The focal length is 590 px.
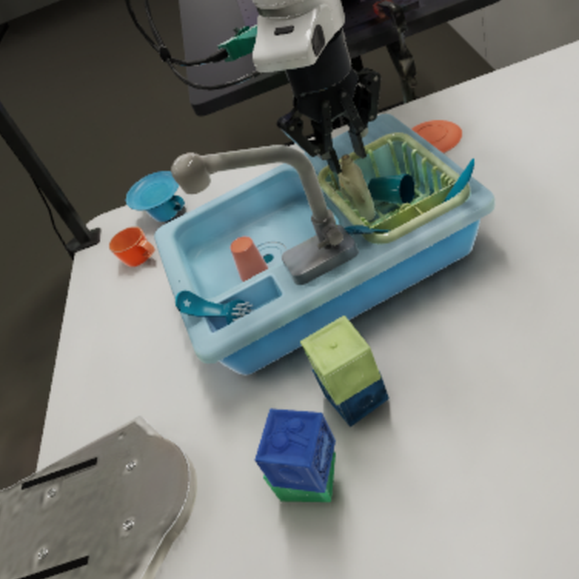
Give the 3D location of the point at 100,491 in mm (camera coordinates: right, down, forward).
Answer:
(-207, 221, 672)

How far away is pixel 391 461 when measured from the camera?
61.0 cm

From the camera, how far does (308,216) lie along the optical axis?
0.849 m

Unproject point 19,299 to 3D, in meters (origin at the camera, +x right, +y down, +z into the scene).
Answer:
(-0.974, 0.032, 2.173)

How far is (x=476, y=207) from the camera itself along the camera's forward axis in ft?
2.220

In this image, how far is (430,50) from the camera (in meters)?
2.480

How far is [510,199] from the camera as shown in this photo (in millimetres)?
804

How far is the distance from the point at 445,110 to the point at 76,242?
27.07 inches

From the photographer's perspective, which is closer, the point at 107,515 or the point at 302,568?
the point at 302,568

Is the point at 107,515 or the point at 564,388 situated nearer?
the point at 564,388

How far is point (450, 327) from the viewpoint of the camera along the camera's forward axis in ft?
2.281

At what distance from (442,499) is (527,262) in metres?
0.315

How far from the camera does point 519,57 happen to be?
1950 millimetres

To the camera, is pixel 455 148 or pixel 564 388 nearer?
pixel 564 388

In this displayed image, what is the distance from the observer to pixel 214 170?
1.866ft

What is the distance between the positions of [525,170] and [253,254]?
40.9cm

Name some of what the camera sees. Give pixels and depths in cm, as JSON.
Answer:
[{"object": "grey metal plate", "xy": [108, 524], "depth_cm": 64.2}, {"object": "lime green building block", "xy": [338, 345], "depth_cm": 59.6}, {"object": "blue utensil", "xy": [199, 308], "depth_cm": 69.9}, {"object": "yellow green dish basket", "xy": [402, 220], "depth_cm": 71.0}, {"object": "grey toy faucet", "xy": [327, 245], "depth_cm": 67.9}, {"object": "blue block", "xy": [299, 441], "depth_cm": 54.2}]

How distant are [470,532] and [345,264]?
0.983ft
